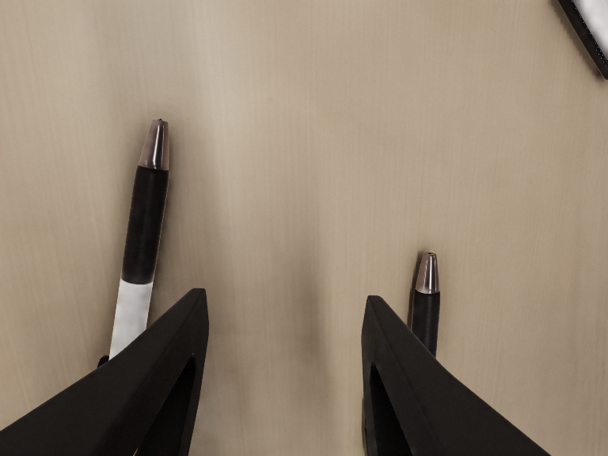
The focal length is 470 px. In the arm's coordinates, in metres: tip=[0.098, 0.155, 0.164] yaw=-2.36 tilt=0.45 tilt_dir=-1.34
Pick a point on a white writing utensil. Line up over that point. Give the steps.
White writing utensil: pixel (148, 183)
Where the gripper would land: (249, 242)
Gap right in the image ≈ -0.034 m
Gap up in the image ≈ 0.022 m
Image right, in the arm's axes = (cos(yaw), sin(yaw)) = (cos(-2.36), sin(-2.36)) = (-0.710, -0.704)
Image up, in the arm's axes = (-sin(yaw), cos(yaw)) = (0.704, -0.710)
Move = gap right * image right + gap up * image up = -0.034 * (-0.710, -0.704) + 0.022 * (0.704, -0.710) = (0.040, 0.008) m
Goal = tip + move = (0.098, 0.155) + (0.040, 0.008) = (0.138, 0.163) m
Distance to move = sqrt(0.040^2 + 0.008^2) = 0.041 m
Lined up to begin with (within 0.02 m)? 0.041 >= 0.02, so no
